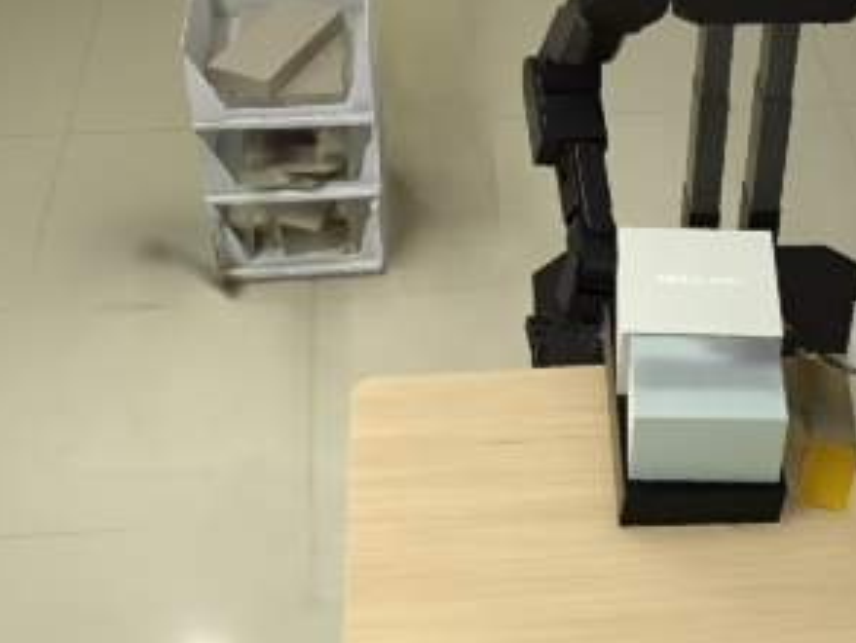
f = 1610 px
Width-wise, the pale blue-green box seen at [670, 434] comes in at 0.6 feet.
